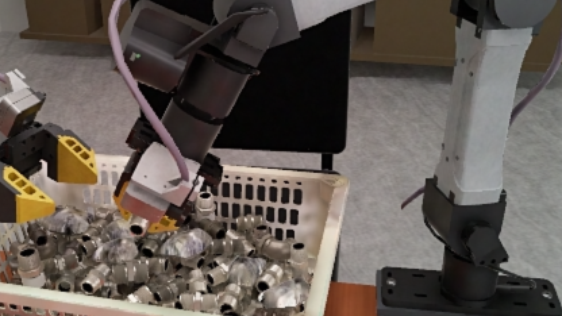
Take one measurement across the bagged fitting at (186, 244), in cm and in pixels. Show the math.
Physical size ≈ 6.8 cm
Endpoints: (160, 253), (210, 237)
Size in pixels = √((210 − 160)² + (253 − 237)²) = 52 px
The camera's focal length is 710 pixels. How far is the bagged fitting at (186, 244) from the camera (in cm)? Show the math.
Distance = focal length × physical size / size in pixels = 710 × 6.8 / 52 = 92.8 cm
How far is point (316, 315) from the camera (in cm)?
68.2
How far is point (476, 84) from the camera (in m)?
0.72
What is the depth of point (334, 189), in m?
0.90
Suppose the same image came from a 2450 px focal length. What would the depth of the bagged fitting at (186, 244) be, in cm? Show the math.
Distance = focal length × physical size / size in pixels = 2450 × 6.8 / 52 = 320.4 cm
